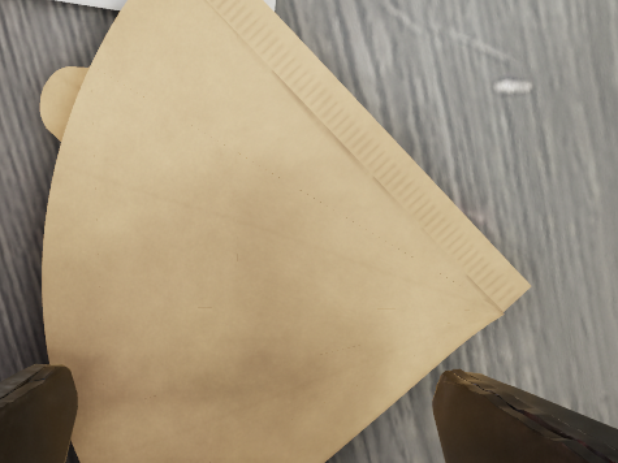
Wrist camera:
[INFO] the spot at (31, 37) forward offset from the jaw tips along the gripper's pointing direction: 6 centimetres.
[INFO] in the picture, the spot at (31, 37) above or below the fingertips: Above.
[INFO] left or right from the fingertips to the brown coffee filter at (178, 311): Left.
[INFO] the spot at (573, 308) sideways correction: 8 centimetres to the right.
